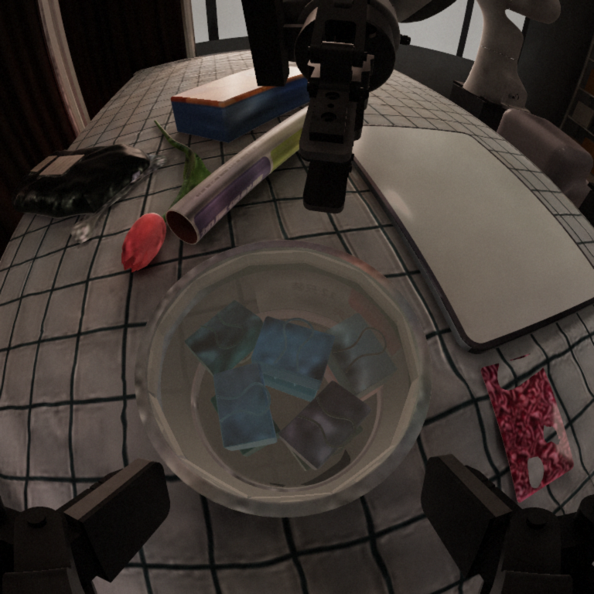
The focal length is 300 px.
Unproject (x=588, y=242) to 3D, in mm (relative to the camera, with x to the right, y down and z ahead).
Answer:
(356, -66, 233)

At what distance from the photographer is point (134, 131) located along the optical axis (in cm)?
34.0

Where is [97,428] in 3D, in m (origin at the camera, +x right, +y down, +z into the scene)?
(-0.110, 0.072, 0.127)

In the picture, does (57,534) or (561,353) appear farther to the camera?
(561,353)

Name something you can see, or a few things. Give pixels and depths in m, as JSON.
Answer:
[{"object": "whiteboard", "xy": [476, 274], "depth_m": 0.186}, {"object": "black package", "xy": [71, 186], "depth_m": 0.221}, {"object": "long cling film tube", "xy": [228, 180], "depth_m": 0.203}, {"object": "pink patterned rectangle", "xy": [526, 441], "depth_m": 0.124}, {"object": "artificial tulip", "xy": [150, 230], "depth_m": 0.179}]

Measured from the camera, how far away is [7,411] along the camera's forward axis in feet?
0.405

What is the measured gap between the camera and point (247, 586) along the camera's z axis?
0.292ft

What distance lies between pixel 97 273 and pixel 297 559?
0.735ft

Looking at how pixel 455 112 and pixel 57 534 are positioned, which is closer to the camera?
pixel 57 534

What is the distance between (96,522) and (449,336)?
188mm

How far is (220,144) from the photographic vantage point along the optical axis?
296 mm

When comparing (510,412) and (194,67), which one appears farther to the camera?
(194,67)

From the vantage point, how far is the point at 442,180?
0.255 meters

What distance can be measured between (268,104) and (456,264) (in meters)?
0.285

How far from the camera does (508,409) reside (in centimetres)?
13.6

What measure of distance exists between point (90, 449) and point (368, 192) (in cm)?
27.6

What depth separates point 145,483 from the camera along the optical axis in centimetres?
6.4

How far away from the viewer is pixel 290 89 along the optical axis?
1.066 feet
